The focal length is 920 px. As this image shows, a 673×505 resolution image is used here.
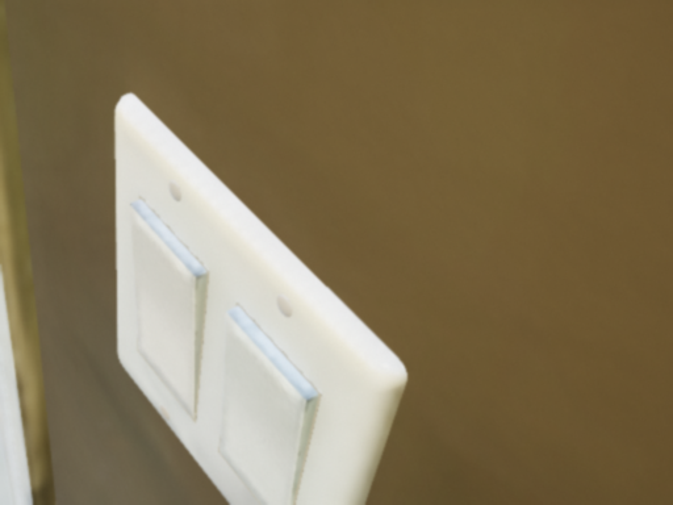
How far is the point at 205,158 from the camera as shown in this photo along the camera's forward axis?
229 mm

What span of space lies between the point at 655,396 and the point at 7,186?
0.882ft

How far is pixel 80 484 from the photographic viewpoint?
1.473ft

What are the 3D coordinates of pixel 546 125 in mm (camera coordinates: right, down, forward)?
(32, -19, 140)

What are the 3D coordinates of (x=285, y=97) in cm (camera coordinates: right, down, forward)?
(-1.1, -3.2, 19.2)

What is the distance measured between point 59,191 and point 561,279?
8.57 inches

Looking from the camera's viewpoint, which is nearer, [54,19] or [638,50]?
[638,50]

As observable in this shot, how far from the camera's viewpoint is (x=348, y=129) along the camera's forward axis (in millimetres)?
179

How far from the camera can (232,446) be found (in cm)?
26.4

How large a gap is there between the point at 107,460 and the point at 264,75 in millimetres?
254

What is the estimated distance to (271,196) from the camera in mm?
211

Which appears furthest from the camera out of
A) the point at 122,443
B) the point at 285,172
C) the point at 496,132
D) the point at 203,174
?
the point at 122,443

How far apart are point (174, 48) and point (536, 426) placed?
12.3 cm

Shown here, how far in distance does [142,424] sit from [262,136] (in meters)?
0.174

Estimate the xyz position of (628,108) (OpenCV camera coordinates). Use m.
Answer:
(0.041, -0.020, 0.128)

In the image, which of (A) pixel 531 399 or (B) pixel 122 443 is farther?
(B) pixel 122 443

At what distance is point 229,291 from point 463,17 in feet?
0.357

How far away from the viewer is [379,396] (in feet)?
0.646

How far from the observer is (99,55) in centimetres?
25.5

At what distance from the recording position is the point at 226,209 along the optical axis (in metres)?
0.222

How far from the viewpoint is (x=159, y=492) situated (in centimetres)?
35.6

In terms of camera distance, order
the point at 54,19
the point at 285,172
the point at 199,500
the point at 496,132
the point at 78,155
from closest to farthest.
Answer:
the point at 496,132 < the point at 285,172 < the point at 54,19 < the point at 78,155 < the point at 199,500

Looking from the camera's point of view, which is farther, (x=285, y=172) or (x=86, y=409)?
(x=86, y=409)
